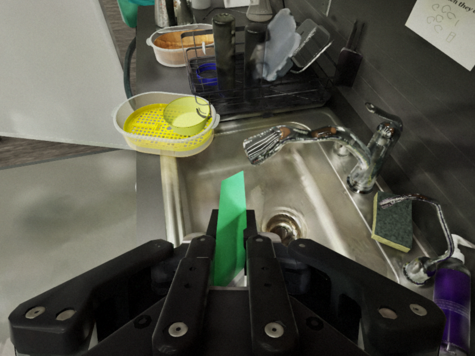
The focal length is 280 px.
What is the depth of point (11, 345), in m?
1.164
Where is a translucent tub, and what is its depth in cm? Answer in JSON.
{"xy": [161, 143], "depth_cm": 66.3}
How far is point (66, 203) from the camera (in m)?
1.610
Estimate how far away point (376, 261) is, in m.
0.562
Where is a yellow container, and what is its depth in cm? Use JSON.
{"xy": [139, 112], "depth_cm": 77.5}
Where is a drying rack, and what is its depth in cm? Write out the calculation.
Pixel: (240, 75)
Opposite edges: (186, 70), (362, 56)
Span in the image = sqrt((362 - 186)^2 + (70 - 56)^2) = 177 px
Real span: about 52.6 cm
Distance from the camera = focal length * real span / span in the image = 280 * 52.6 / 177 = 83.2 cm
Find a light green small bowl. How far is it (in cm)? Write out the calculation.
Pixel: (179, 114)
Opposite edges: (167, 104), (205, 126)
Span in the image = sqrt((205 - 167)^2 + (126 - 104)^2) = 44 px
Real span: about 11.6 cm
Distance from the camera = focal length * real span / span in the image = 280 * 11.6 / 44 = 73.8 cm
